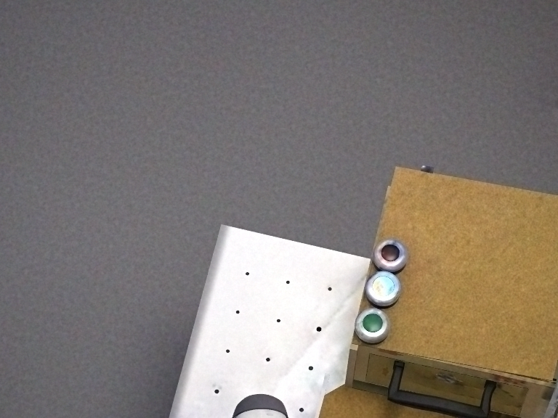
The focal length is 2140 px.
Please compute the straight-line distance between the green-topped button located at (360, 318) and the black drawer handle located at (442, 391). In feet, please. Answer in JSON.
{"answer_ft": 0.9}
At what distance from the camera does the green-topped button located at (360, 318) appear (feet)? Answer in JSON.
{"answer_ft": 14.3}
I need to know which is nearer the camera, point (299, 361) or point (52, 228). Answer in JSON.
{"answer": "point (299, 361)"}
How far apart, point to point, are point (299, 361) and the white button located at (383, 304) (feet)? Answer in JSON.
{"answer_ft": 1.6}
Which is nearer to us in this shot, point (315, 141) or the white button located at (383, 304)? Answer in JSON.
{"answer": "white button located at (383, 304)"}
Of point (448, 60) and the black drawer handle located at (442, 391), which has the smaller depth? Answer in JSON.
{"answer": "black drawer handle located at (442, 391)"}
